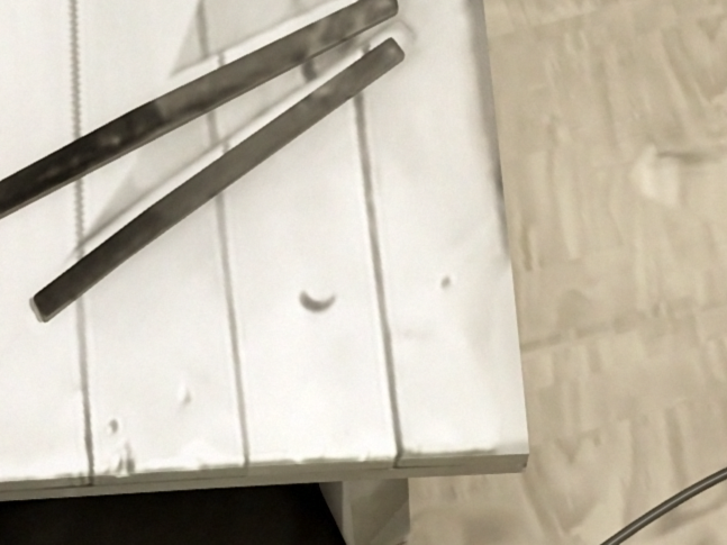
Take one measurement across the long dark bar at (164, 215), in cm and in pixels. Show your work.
True size ≈ 29.4 cm
Opposite edges: (36, 310), (398, 43)
Size in pixels = √((398 - 36)² + (310 - 43)²) = 450 px
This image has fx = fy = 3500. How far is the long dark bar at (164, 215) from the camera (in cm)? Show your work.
Distance from the camera = focal length · true size / size in pixels = 3500 · 29.4 / 450 = 228.7 cm
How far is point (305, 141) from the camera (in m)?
2.23
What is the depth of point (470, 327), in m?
2.17
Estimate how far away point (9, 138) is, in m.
2.22
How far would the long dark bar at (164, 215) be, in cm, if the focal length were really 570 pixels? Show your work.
Distance from the camera = focal length · true size / size in pixels = 570 · 29.4 / 450 = 37.2 cm
